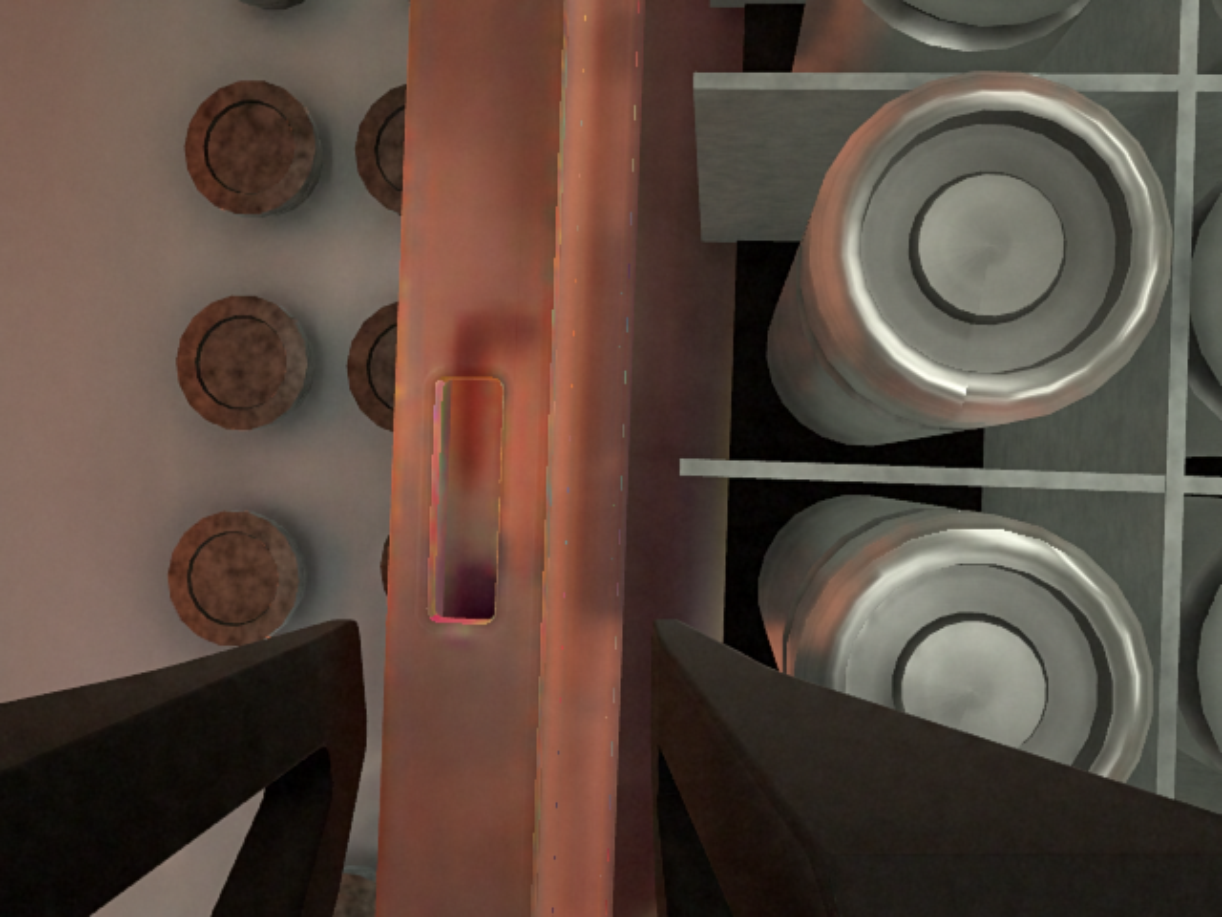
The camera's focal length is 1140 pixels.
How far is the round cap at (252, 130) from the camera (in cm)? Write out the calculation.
Actual size ≈ 2.4 cm
Opposite edges: (252, 80), (252, 217)
Size in the image = 217 − 80 = 137 px
Distance from the camera = focal length × actual size ÷ size in the image = 1140 × 2.4 ÷ 137 = 20.0 cm
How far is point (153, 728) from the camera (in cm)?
6.7
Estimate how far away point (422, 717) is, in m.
0.102
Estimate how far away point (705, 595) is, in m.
0.195
